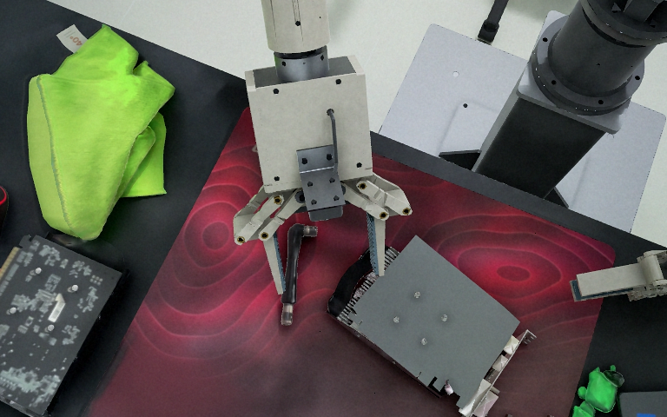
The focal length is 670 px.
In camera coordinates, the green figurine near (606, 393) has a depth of 664 millimetres.
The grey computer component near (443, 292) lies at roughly 673 millimetres from the camera.
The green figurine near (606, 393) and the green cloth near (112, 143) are 563 millimetres apart.
